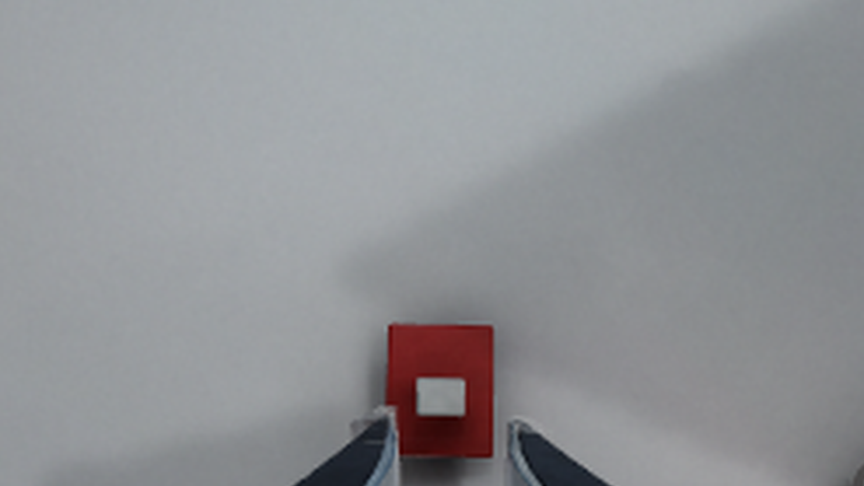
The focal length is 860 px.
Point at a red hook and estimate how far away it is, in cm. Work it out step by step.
Pixel: (425, 365)
Edges: (438, 325), (438, 457)
Size in pixels = 457 - 325 = 132 px
Real size ≈ 2.9 cm
Depth = focal length · real size / size in pixels = 860 · 2.9 / 132 = 18.9 cm
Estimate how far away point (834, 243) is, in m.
0.214
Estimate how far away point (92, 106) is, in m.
0.218
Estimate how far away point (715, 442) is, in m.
0.206
